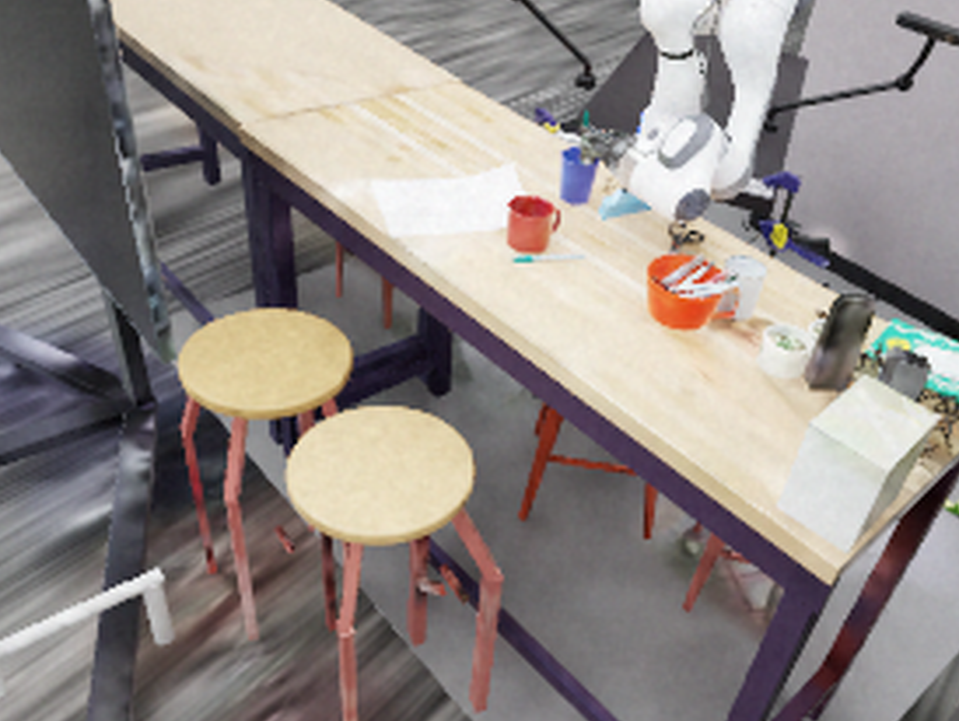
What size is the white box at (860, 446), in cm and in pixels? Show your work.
Actual span ~ 21.4 cm
Opposite edges: (813, 531), (892, 392)
Span in pixels = sqrt((892 - 813)**2 + (531 - 392)**2) = 160 px
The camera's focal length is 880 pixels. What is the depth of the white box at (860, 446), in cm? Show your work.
Distance = focal length * actual span / span in pixels = 880 * 21.4 / 160 = 117.7 cm
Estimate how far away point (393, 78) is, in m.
2.162
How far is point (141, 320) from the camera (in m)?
1.528
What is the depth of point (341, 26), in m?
2.387
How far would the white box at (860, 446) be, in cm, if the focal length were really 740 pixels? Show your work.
Distance = focal length * actual span / span in pixels = 740 * 21.4 / 160 = 99.0 cm
